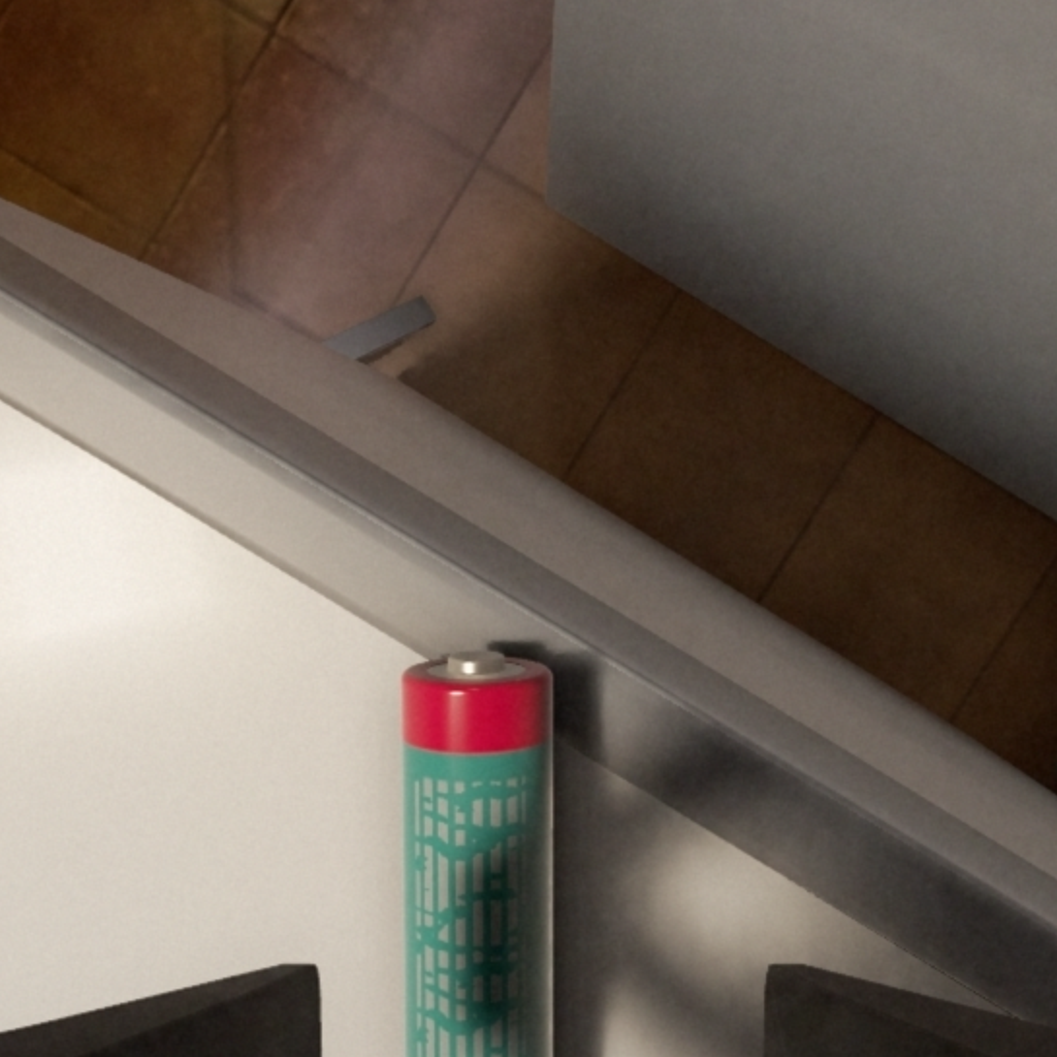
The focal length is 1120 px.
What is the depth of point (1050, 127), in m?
0.374
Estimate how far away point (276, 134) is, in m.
0.926
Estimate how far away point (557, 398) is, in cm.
94.4
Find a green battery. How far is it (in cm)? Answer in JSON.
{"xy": [447, 770], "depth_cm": 9.8}
